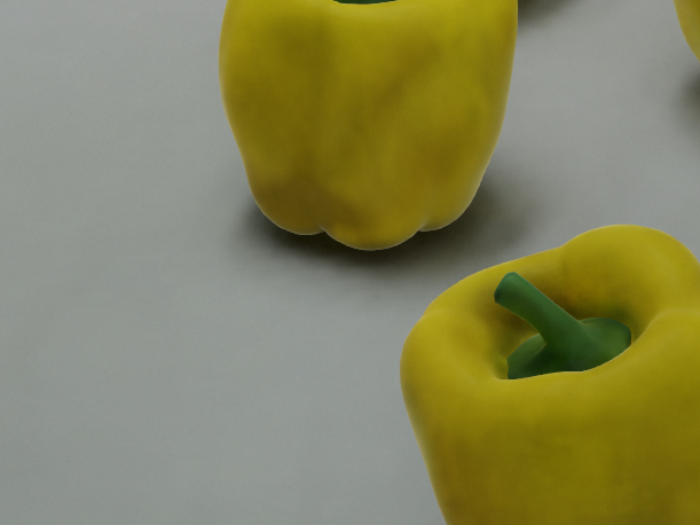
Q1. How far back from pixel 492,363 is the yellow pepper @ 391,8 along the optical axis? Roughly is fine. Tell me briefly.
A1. 0.13 meters, approximately.

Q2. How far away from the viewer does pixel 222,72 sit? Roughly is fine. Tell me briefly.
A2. Roughly 0.90 meters from the viewpoint.

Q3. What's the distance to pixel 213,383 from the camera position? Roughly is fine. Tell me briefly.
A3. It's roughly 0.86 meters from the lens.

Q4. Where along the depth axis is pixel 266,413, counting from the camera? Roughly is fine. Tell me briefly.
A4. About 0.85 meters.

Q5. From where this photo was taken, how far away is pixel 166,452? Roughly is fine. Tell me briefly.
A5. It's 0.83 meters away.

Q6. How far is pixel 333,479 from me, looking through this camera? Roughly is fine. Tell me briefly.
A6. The depth is 0.82 meters.

